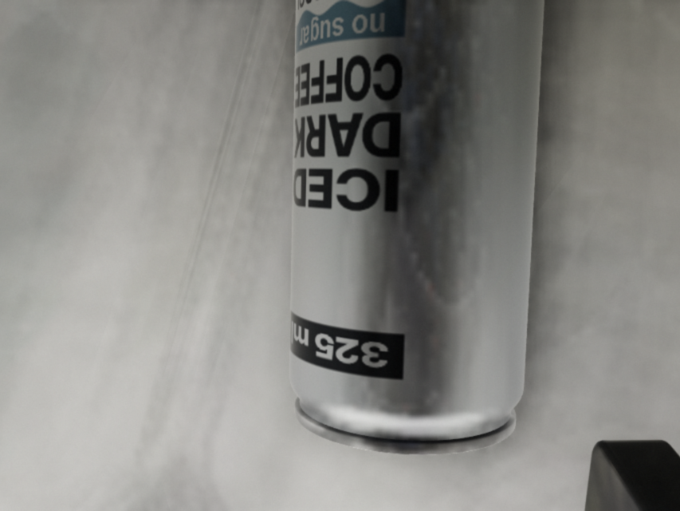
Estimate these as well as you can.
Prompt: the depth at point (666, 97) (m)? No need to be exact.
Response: 0.18

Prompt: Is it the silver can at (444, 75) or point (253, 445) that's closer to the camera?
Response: silver can at (444, 75)

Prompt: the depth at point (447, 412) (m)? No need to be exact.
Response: 0.15

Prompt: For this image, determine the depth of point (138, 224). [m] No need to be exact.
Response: 0.18

